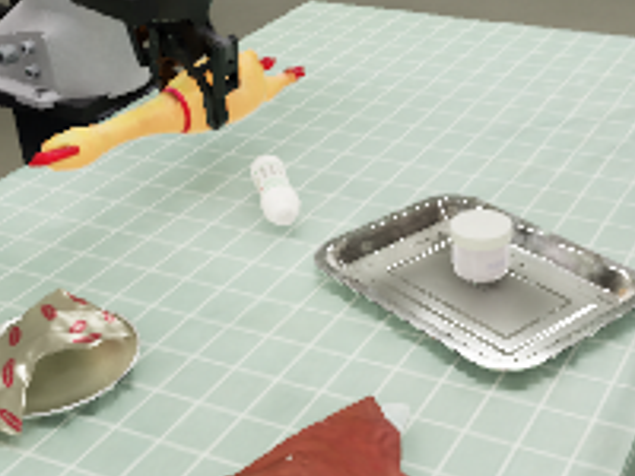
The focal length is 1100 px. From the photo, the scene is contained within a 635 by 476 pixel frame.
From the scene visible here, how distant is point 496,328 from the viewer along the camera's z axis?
2.849 ft

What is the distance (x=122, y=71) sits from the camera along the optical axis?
1.344 metres

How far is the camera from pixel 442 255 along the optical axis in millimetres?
975

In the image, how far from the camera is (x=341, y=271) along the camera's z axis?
3.062 feet

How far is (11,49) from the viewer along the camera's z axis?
1.349 metres

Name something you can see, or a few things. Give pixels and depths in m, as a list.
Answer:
- white bottle (268, 169): 1.084 m
- metal tray (563, 296): 0.900 m
- orange rubber chicken (176, 99): 1.063 m

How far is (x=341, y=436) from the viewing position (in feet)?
2.334

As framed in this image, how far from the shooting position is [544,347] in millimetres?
840
